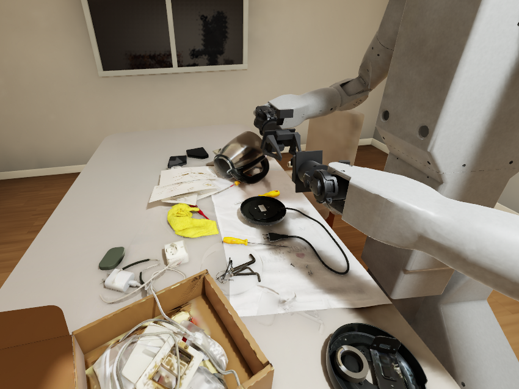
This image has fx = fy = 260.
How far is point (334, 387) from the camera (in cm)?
43.4
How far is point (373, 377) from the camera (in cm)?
45.3
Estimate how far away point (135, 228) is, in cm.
82.8
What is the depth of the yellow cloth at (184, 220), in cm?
82.5
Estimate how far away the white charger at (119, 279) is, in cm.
64.6
